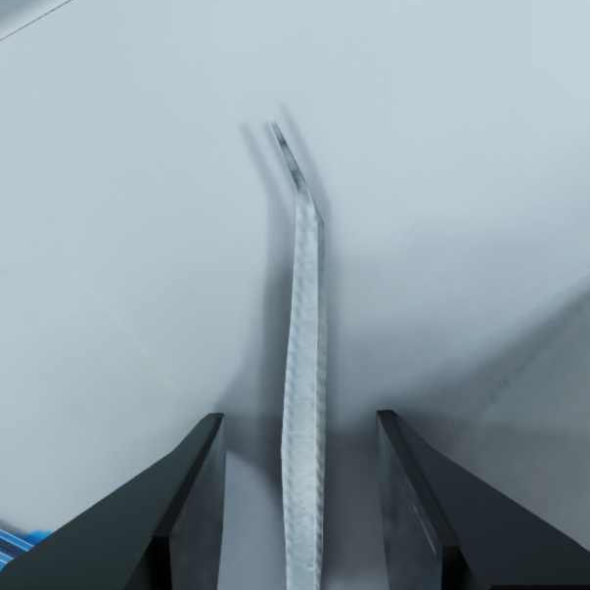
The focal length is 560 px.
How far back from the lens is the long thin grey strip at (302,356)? I'd estimate 14.7 cm.
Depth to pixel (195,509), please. The depth is 11.6 cm.
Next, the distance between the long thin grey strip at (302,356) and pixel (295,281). Best guess: 2.1 cm.
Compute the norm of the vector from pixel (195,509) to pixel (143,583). It comes to 2.5 cm.
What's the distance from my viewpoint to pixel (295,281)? Close to 14.0 cm.
